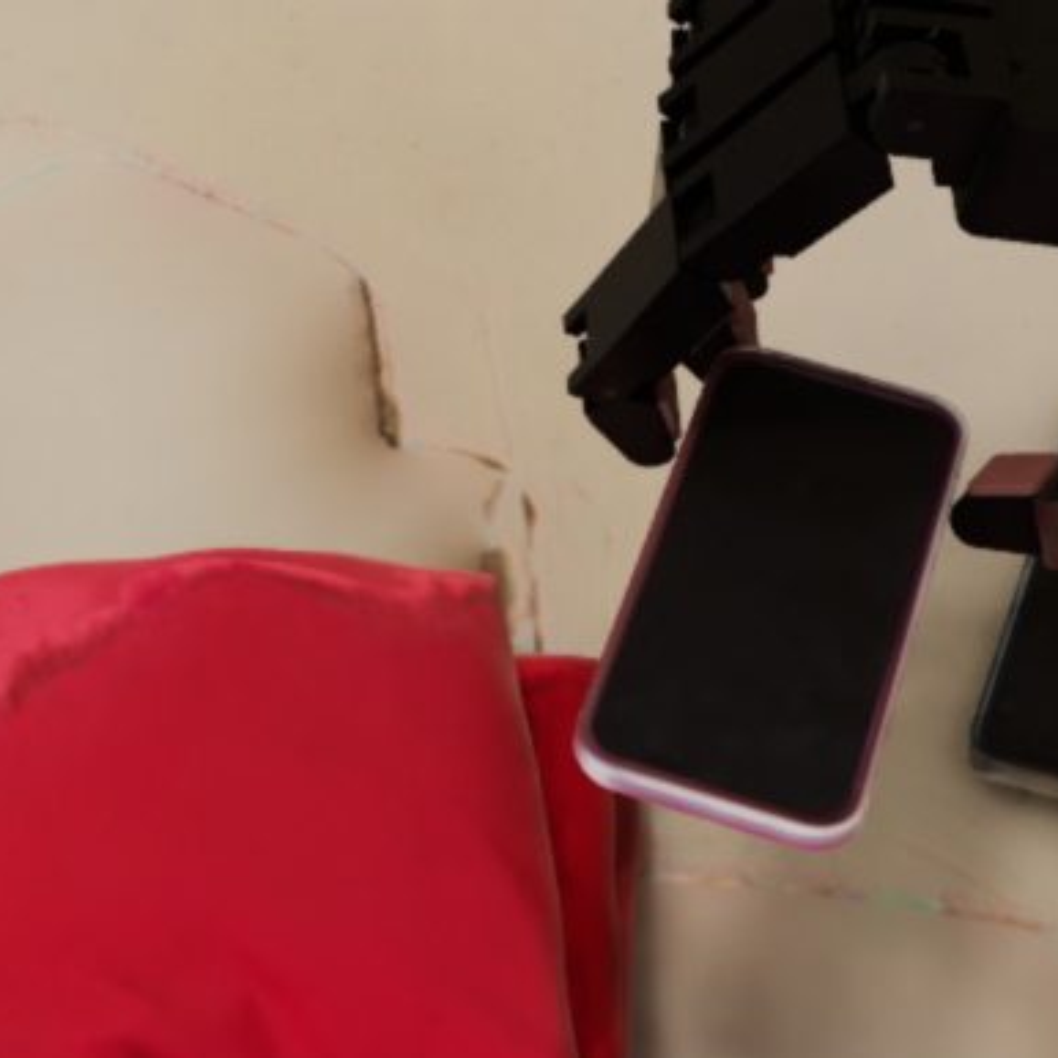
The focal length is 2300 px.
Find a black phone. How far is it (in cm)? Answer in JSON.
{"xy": [779, 615], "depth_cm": 60.7}
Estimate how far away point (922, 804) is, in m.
0.789
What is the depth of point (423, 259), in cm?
95.9
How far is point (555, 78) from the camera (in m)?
1.008
